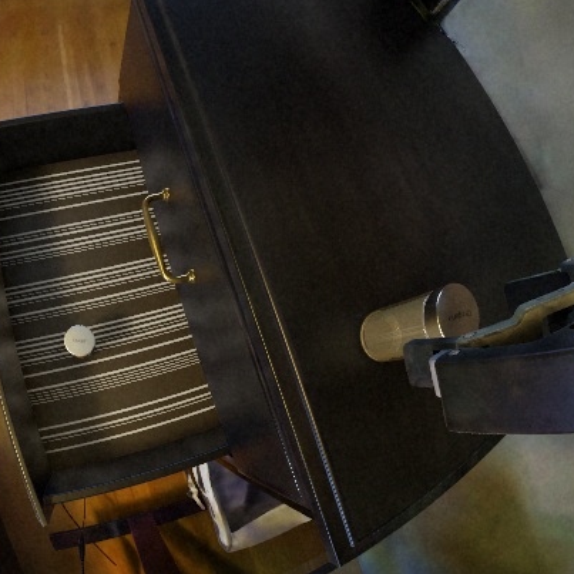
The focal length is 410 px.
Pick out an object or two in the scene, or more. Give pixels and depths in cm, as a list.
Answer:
- jar (383, 339): 30.0 cm

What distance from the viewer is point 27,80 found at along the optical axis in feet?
4.39

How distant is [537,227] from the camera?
0.50m

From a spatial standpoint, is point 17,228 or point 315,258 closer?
point 315,258

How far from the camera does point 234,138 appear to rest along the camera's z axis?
1.063ft

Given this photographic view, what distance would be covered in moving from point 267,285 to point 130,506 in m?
1.31

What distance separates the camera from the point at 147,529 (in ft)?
3.47

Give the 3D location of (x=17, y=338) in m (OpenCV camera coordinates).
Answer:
(-0.414, 0.104, 0.548)

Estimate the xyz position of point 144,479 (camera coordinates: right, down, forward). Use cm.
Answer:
(-16.5, 25.6, 46.8)

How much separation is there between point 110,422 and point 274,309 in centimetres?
43.5

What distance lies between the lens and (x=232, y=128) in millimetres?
326

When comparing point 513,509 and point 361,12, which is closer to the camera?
point 361,12

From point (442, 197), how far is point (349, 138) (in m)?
0.12

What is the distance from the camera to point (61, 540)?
1035mm

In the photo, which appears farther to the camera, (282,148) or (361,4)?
(361,4)

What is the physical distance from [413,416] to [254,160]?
0.26 meters

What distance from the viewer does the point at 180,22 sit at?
33.1 centimetres

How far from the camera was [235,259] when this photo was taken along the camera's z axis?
1.003ft
